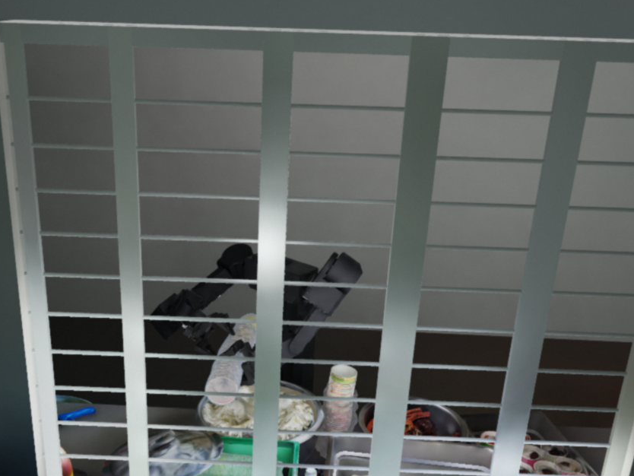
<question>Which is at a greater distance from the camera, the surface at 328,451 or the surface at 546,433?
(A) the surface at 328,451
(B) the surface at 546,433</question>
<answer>(B)</answer>
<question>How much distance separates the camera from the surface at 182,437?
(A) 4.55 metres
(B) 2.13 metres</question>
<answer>(B)</answer>
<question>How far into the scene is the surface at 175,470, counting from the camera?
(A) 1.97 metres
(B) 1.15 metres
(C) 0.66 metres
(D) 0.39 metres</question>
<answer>(A)</answer>
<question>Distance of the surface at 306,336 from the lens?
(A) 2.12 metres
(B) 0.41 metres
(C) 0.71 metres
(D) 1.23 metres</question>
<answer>(A)</answer>
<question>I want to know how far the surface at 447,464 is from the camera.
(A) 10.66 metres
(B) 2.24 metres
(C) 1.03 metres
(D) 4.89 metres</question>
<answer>(B)</answer>
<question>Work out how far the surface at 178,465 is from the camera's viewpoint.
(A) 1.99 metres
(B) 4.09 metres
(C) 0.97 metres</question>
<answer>(A)</answer>
